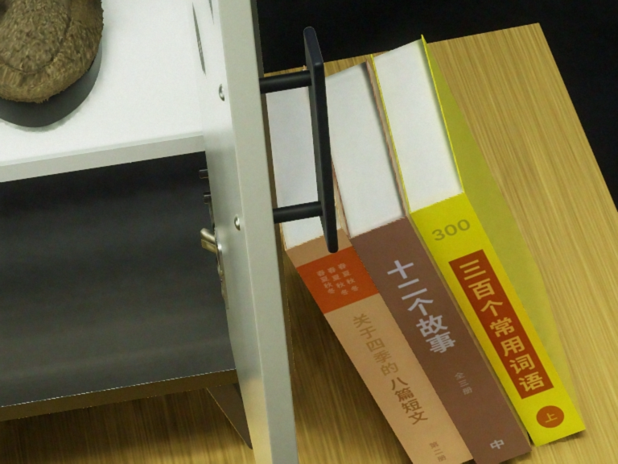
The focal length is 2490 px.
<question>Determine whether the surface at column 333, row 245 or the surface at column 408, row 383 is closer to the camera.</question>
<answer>the surface at column 333, row 245</answer>
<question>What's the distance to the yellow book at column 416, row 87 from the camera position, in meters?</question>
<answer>about 1.66m</answer>
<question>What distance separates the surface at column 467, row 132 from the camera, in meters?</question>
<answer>about 1.74m</answer>
